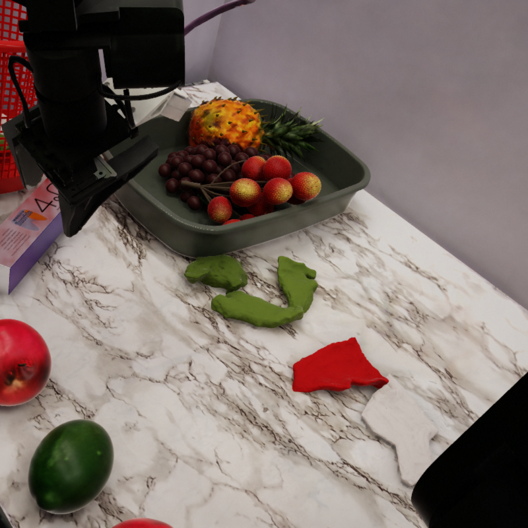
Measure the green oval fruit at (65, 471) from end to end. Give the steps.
Real span ≈ 8.2 cm
Endpoints: (35, 502), (106, 431)
Apparent span = √((106 - 35)² + (502 - 431)²) = 100 px
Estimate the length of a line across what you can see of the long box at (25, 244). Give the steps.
Real span ≈ 6.0 cm
Endpoints: (2, 222), (40, 258)
Apparent span = √((40 - 2)² + (258 - 222)²) = 52 px
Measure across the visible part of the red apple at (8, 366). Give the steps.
Real span ≈ 7.8 cm
Endpoints: (8, 318), (8, 405)
Apparent span = 405 - 318 = 87 px
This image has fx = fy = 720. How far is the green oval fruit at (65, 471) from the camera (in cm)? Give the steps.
Depth = focal length × real span / apparent span = 720 × 8.2 / 100 = 59.0 cm
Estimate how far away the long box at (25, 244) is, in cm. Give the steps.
Depth = focal length × real span / apparent span = 720 × 6.0 / 52 = 83.1 cm
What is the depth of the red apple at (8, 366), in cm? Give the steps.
Depth = focal length × real span / apparent span = 720 × 7.8 / 87 = 64.6 cm
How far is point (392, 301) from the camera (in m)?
0.906
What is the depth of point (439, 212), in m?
1.024
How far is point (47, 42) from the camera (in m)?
0.559
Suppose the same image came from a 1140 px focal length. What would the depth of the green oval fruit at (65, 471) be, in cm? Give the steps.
Depth = focal length × real span / apparent span = 1140 × 8.2 / 100 = 93.5 cm
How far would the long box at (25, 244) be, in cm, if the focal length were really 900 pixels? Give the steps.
Depth = focal length × real span / apparent span = 900 × 6.0 / 52 = 103.8 cm
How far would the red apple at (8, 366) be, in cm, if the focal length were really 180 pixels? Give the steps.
Depth = focal length × real span / apparent span = 180 × 7.8 / 87 = 16.1 cm
